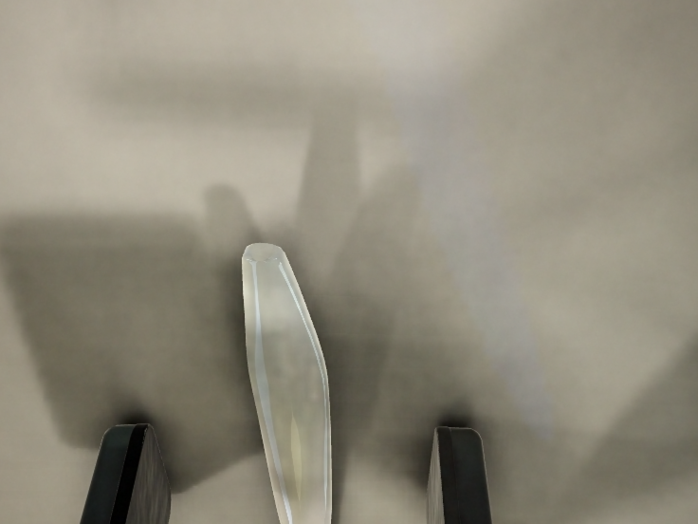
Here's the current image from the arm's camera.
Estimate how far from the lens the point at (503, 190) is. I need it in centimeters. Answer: 9 cm.
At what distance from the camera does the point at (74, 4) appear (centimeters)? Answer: 8 cm.
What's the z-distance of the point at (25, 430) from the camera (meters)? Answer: 0.12 m.
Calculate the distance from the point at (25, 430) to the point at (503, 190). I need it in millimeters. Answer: 79 mm.
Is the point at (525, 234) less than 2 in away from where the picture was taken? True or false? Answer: False.
